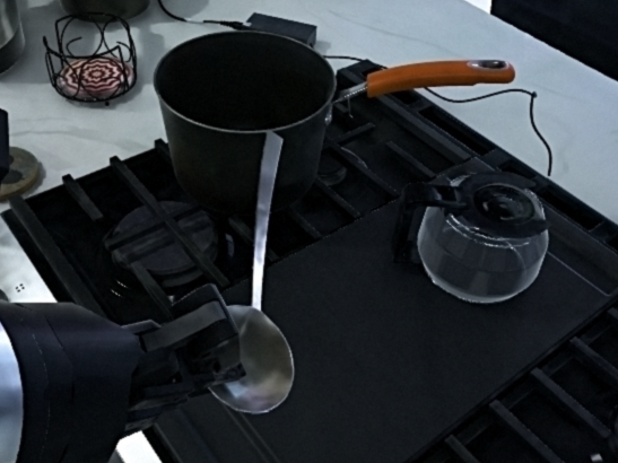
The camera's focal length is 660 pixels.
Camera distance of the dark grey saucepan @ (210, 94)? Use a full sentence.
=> In camera coordinates, the dark grey saucepan @ (210, 94) has a depth of 79.0 centimeters.
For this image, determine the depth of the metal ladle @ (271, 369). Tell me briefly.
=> The camera depth at the metal ladle @ (271, 369) is 39.7 centimeters.
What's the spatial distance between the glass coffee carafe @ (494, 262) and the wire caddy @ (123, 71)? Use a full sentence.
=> The vector from the glass coffee carafe @ (494, 262) to the wire caddy @ (123, 71) has a length of 57.2 centimeters.
